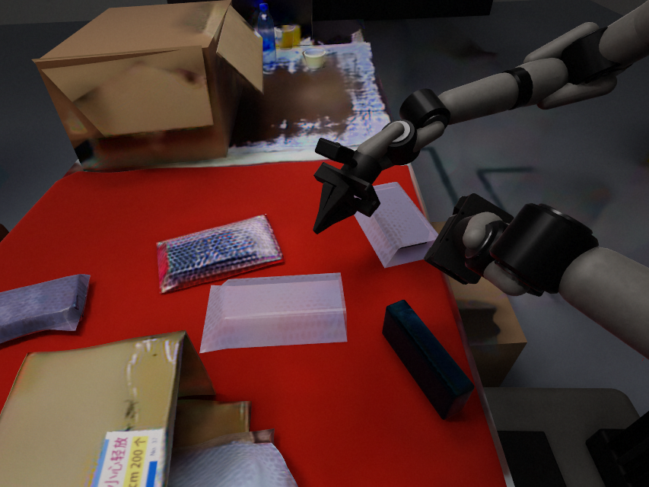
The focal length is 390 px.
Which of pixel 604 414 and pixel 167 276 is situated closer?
pixel 167 276

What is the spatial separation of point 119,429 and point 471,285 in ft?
3.90

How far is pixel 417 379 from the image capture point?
57.0cm

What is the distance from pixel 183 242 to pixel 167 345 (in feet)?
1.19

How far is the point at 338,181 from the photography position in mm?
618

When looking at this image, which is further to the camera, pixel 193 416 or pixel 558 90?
pixel 558 90

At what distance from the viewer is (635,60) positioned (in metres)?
0.61

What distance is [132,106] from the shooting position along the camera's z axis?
0.86m

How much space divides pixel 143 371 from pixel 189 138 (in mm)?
727

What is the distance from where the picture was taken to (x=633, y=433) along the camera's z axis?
2.946 ft

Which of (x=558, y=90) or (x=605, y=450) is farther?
(x=605, y=450)

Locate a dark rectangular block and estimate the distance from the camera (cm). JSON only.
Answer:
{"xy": [423, 367], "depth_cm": 54.1}

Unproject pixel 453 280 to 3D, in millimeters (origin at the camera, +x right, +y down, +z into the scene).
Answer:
(429, 124, 1352)

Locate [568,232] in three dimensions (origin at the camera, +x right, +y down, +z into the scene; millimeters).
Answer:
(190, -9, 321)

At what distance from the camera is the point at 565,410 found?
1.12m

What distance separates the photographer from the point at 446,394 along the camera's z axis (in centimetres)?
50.7

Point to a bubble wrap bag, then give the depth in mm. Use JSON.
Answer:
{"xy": [287, 319], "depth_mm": 609}

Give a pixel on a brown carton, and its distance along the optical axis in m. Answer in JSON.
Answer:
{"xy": [128, 82], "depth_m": 0.856}

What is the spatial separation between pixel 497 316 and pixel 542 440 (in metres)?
0.34

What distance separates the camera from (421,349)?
53.8 cm

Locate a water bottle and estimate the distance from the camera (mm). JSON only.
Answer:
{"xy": [263, 25], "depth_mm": 1457}
